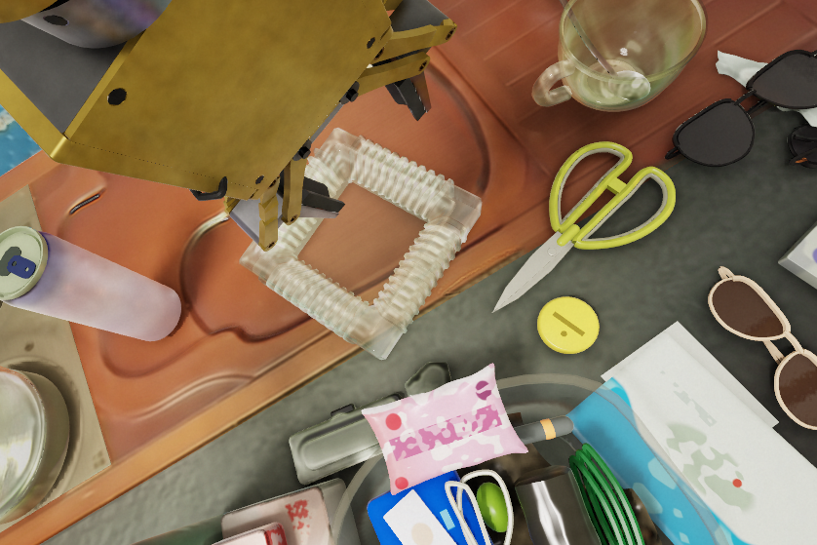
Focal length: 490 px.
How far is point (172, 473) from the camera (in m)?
0.453
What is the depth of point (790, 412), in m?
0.346
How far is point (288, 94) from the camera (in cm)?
15.3
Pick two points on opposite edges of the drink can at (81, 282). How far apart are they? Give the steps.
True size: about 5.6 cm
Edge pixels: (70, 320), (91, 252)
Size in the image = sqrt((91 - 70)^2 + (320 - 252)^2) = 71 px
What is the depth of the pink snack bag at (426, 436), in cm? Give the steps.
True size: about 8.6 cm
Edge pixels: (383, 452), (504, 409)
Size in the image = sqrt((504 - 383)^2 + (452 - 409)^2) = 128 px
Distance from the camera = focal length * true size / size in the image = 490 * 8.6 / 128 = 32.9 cm
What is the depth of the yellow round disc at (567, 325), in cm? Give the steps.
True size: about 4.7 cm
Edge pixels: (548, 345), (588, 305)
Size in the image = sqrt((588 - 548)^2 + (345 - 305)^2) = 57 px
Distance from the camera = focal length * true size / size in the image = 490 * 4.7 / 57 = 40.4 cm
